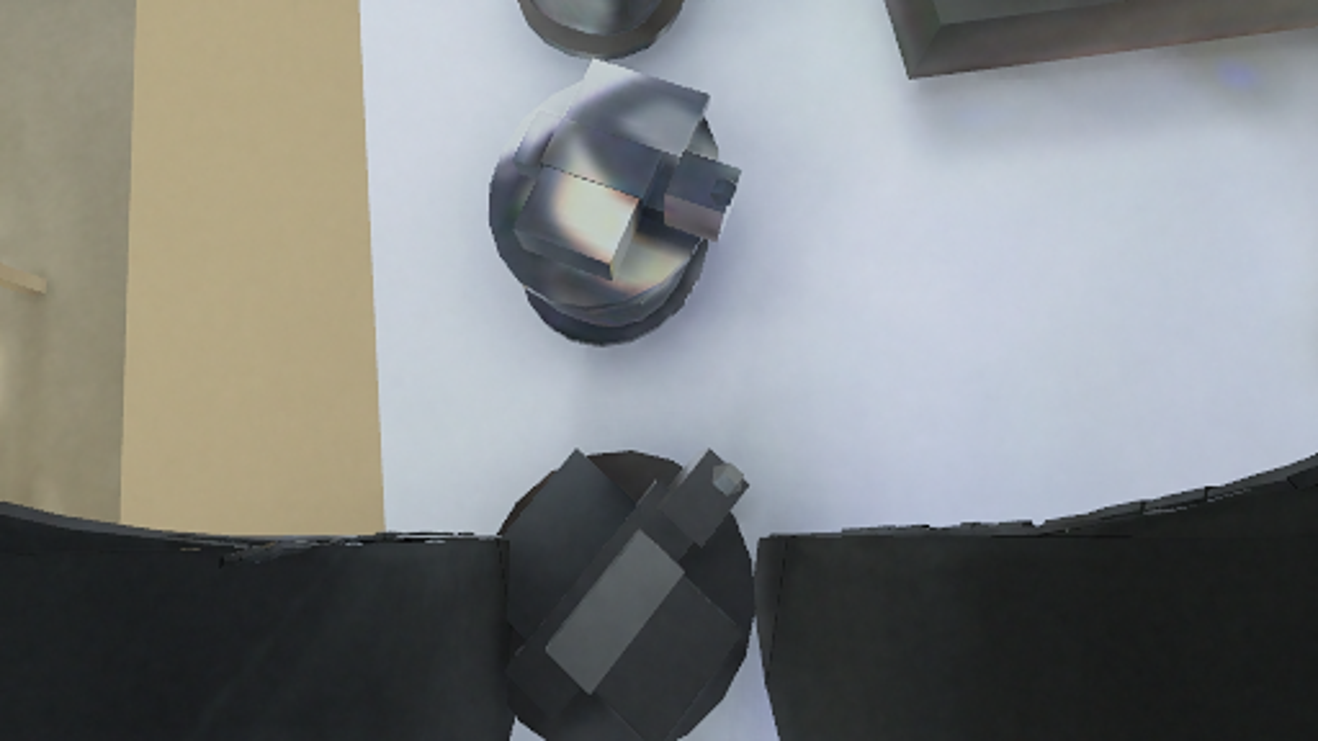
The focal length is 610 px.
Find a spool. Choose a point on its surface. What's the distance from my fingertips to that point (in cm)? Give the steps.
Where the fingertips would meet: at (643, 525), depth ~ 8.3 cm
Spool: at (616, 634), depth ~ 6.4 cm
Forward = object depth - fingertip depth = 6.4 - 8.3 = -1.9 cm
Right of the fingertips ~ -0.2 cm
Down from the fingertips ~ 0.7 cm
Straight-line distance = sqrt(forward**2 + right**2 + down**2) = sqrt((-1.9)**2 + (-0.2)**2 + 0.7**2) = 2.0 cm
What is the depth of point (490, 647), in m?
0.063
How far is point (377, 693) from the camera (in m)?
0.040
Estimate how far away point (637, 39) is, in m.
0.111
